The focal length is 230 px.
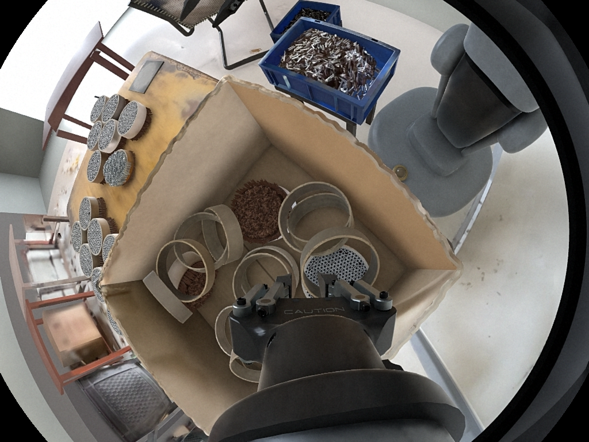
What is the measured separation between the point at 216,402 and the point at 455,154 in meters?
0.981

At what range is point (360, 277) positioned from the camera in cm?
27.4

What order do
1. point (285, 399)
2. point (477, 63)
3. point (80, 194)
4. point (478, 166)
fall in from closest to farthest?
1. point (285, 399)
2. point (477, 63)
3. point (80, 194)
4. point (478, 166)

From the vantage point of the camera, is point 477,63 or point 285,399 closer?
point 285,399

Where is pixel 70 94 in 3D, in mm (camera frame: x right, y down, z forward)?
(-1218, -690, 664)

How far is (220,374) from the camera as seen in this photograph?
0.990 feet

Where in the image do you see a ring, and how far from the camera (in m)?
(314,243), 0.233 m

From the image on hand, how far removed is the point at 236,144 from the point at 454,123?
1.714ft

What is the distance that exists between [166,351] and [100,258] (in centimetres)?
38.5

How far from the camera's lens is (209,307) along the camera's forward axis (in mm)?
383

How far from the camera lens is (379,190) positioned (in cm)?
19.9

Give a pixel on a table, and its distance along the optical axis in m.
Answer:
(75, 84), 0.669 m

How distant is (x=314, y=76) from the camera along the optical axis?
62.5cm

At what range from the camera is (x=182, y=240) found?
28.0 cm

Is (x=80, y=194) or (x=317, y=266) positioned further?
(x=80, y=194)

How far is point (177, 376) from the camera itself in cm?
23.9

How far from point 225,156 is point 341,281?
235mm

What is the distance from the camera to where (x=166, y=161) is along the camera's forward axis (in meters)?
0.217

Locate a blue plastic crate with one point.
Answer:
(276, 77)

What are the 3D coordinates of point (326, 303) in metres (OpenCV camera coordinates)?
(0.019, 0.049, 0.128)
